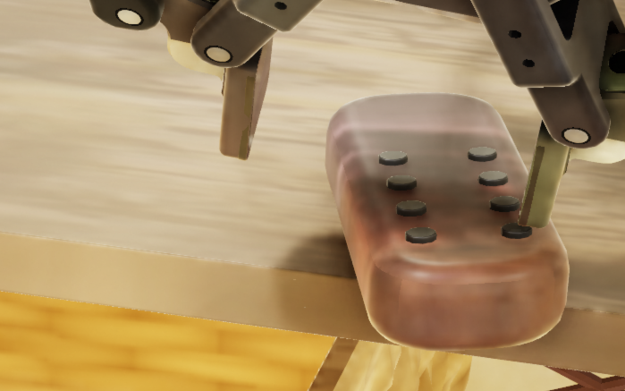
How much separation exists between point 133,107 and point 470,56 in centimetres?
10.3

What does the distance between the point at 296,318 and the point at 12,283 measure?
68 mm

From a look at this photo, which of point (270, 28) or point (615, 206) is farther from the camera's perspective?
point (615, 206)

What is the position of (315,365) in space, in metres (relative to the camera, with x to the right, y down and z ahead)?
(0.001, 0.060, 0.897)

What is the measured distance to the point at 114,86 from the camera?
26.65 inches

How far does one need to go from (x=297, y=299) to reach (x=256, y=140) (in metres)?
0.08

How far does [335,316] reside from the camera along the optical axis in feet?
1.88

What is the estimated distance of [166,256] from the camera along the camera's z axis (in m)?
0.58

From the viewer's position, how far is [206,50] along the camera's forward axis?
1.651ft

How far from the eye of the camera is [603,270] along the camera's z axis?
1.892 feet

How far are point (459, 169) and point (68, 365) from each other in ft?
1.20

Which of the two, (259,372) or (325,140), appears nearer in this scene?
(325,140)

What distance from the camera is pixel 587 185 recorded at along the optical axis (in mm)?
624

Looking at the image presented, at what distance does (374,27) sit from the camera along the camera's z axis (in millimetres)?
730

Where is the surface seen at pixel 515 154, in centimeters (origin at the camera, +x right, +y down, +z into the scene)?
(4.7, -0.9, 58.7)

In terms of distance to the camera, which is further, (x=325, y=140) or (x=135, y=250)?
(x=325, y=140)

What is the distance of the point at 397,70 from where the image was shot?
696 millimetres

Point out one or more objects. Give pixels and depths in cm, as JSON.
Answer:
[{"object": "remote", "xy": [449, 242], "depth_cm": 53.7}]
